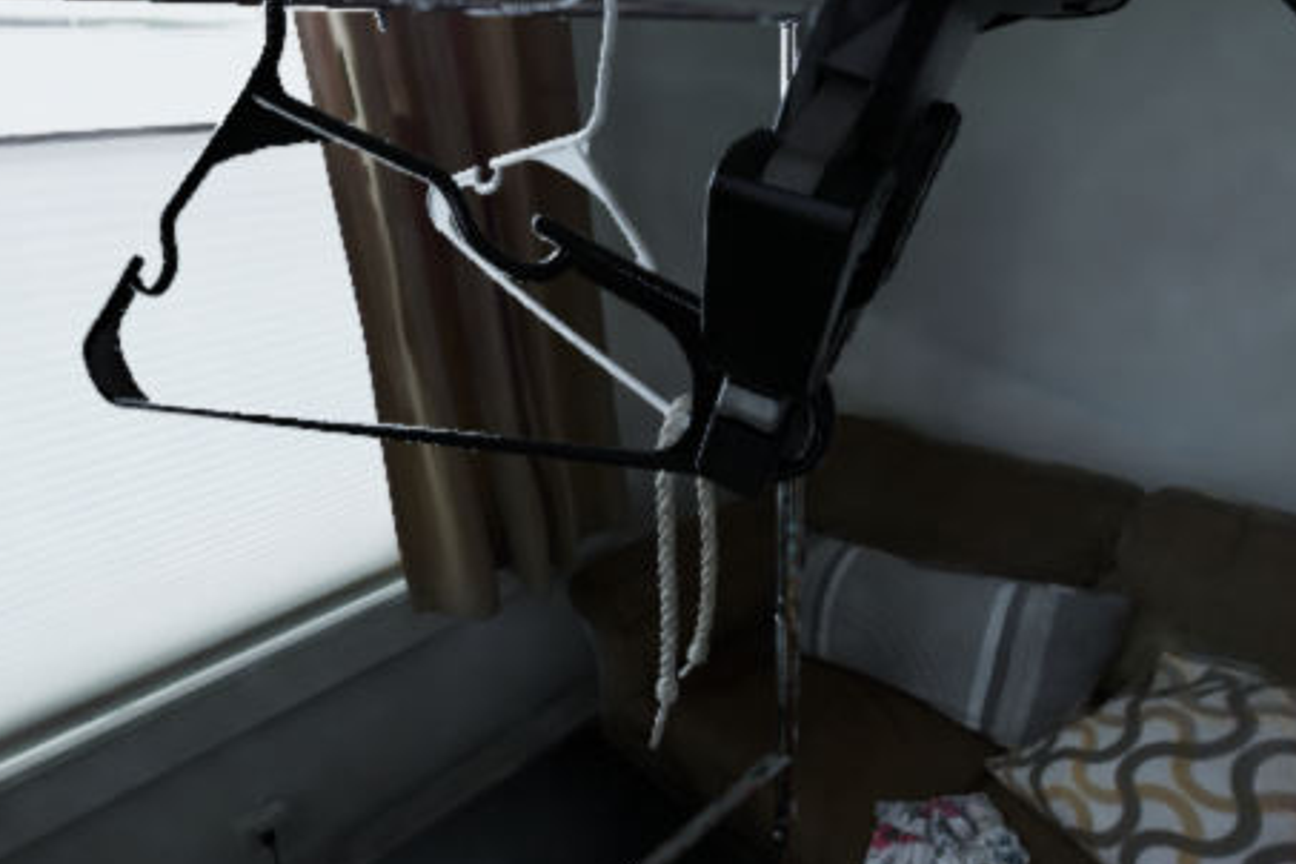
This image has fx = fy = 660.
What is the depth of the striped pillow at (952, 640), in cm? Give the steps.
Real size ≈ 29.1 cm
Endpoints: (939, 709), (967, 569)
Apparent size = √((967 − 939)² + (709 − 569)²) = 143 px
Depth = focal length × real size / apparent size = 660 × 29.1 / 143 = 134.3 cm
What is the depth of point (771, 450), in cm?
18.9
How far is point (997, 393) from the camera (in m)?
1.732
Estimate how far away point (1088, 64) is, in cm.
137.6
